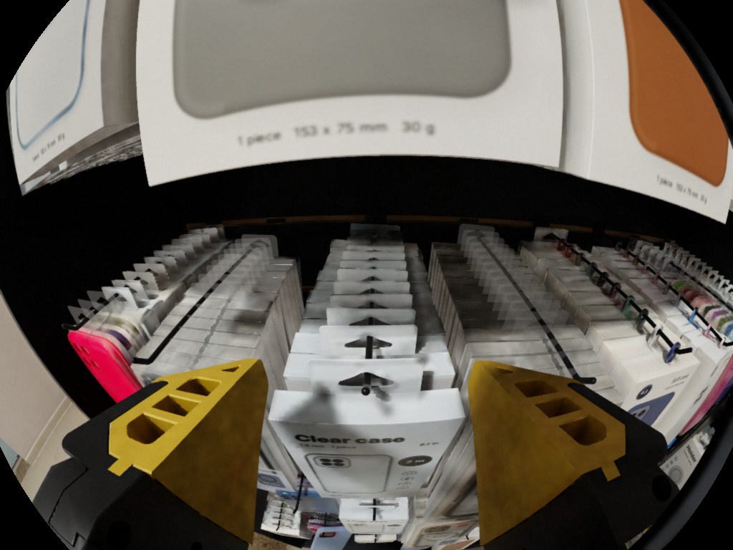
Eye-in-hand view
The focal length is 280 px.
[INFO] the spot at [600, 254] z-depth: 264 mm
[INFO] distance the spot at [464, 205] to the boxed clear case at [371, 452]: 278 mm
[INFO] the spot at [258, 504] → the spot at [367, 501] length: 391 mm
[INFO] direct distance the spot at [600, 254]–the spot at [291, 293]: 368 mm
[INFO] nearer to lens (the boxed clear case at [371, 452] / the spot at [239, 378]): the spot at [239, 378]
